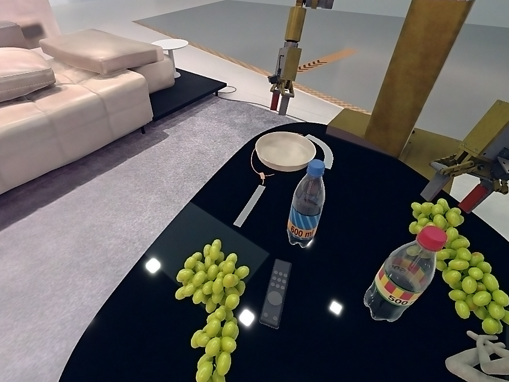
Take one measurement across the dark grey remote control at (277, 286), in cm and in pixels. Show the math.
Actual size: about 13.6 cm
Opposite edges: (268, 325), (284, 260)
Apparent size = sqrt((284 - 268)^2 + (325 - 260)^2) = 67 px
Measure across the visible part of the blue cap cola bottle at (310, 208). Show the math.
Actual size: about 6.2 cm
Opposite edges: (291, 204), (321, 211)
Apparent size = sqrt((321 - 291)^2 + (211 - 204)^2) = 31 px
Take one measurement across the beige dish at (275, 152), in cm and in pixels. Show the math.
Actual size: about 19.2 cm
Opposite edges: (256, 151), (315, 151)
Apparent size = 315 - 256 = 59 px
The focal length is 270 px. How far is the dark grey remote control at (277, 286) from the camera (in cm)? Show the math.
Depth = focal length * actual size / apparent size = 270 * 13.6 / 67 = 54.8 cm
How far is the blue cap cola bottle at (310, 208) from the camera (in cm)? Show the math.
Depth = focal length * actual size / apparent size = 270 * 6.2 / 31 = 54.0 cm
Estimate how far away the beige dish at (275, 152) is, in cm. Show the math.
Depth = focal length * actual size / apparent size = 270 * 19.2 / 59 = 87.9 cm
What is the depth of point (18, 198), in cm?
130.0
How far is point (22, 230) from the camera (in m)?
1.152
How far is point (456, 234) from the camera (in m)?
0.552
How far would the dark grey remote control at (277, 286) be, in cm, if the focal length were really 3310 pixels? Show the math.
Depth = focal length * actual size / apparent size = 3310 * 13.6 / 67 = 671.9 cm
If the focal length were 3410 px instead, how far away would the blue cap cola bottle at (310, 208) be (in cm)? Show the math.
Depth = focal length * actual size / apparent size = 3410 * 6.2 / 31 = 682.0 cm
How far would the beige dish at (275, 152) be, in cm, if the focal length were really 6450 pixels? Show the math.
Depth = focal length * actual size / apparent size = 6450 * 19.2 / 59 = 2099.0 cm
